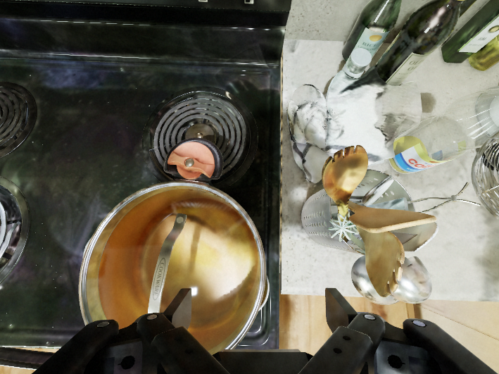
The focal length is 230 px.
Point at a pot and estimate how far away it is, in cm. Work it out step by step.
Pixel: (187, 152)
Endpoints: (166, 155), (223, 165)
Apparent size = sqrt((223 - 166)^2 + (165 - 155)^2) = 58 px
Real size: about 7.8 cm
Depth = focal length * real size / apparent size = 230 * 7.8 / 58 = 30.9 cm
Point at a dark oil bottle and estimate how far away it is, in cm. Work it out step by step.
Pixel: (407, 52)
Endpoints: (405, 22), (434, 51)
Apparent size = sqrt((434 - 405)^2 + (51 - 22)^2) = 41 px
Real size: about 7.5 cm
Depth = focal length * real size / apparent size = 230 * 7.5 / 41 = 42.1 cm
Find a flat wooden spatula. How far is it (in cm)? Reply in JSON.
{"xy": [387, 216], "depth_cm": 24.1}
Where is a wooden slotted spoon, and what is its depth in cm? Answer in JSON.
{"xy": [339, 187], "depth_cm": 31.0}
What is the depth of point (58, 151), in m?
0.476
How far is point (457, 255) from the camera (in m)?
0.477
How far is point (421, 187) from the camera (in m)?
0.511
